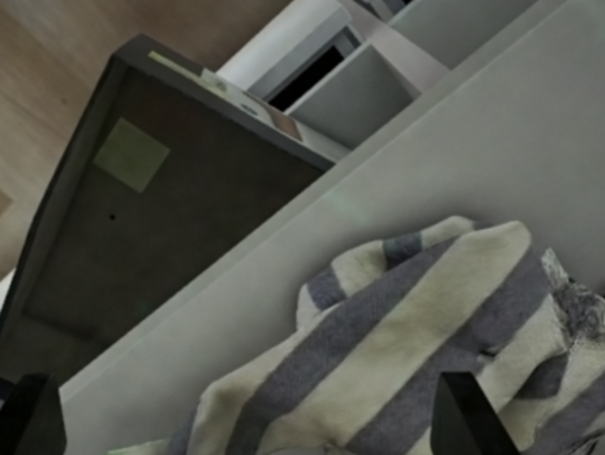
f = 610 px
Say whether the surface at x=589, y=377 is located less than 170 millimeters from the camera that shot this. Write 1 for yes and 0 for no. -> 0
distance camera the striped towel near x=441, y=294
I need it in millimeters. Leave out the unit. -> 286
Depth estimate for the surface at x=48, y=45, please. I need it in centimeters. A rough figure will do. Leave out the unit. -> 86
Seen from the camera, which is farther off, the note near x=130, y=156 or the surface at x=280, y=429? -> note near x=130, y=156
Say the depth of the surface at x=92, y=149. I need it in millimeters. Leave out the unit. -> 512
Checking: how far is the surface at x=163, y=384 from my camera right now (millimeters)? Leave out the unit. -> 378
